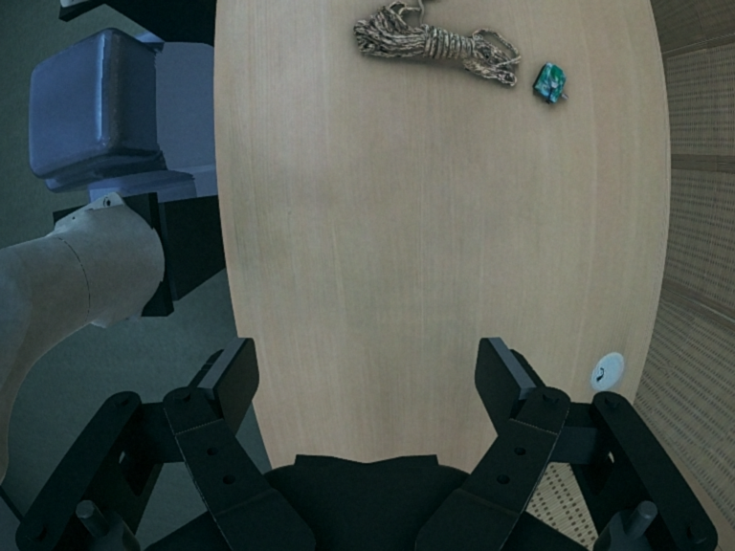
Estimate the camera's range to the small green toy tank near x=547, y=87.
Looks like 36.7 centimeters.

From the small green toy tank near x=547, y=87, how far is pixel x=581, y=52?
It's about 10.8 centimeters.

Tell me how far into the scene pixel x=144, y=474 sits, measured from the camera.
That's 7.5 centimeters.

